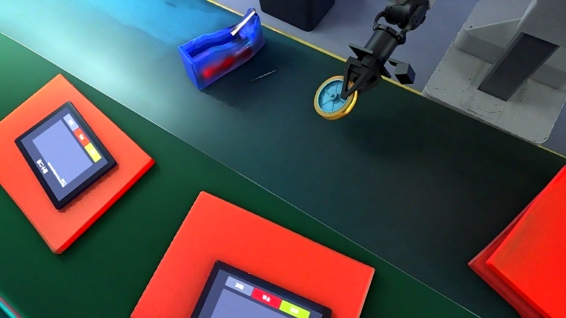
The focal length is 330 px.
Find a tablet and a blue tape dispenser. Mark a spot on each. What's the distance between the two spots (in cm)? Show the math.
Tablet: pixel (64, 152), depth ≈ 80.2 cm
Blue tape dispenser: pixel (200, 59), depth ≈ 78.6 cm
Gap across the image ≈ 40.2 cm
Depth gap = 80.2 - 78.6 = 1.6 cm
Distance = √(gap across the image² + depth gap²) = √(40.2² + 1.6²) = 40.2 cm
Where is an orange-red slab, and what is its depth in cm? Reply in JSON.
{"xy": [55, 224], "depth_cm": 74.5}
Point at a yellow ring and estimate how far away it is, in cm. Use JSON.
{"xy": [329, 105], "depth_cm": 73.2}
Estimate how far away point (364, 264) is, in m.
0.65
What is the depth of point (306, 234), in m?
0.70
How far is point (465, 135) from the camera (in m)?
0.75
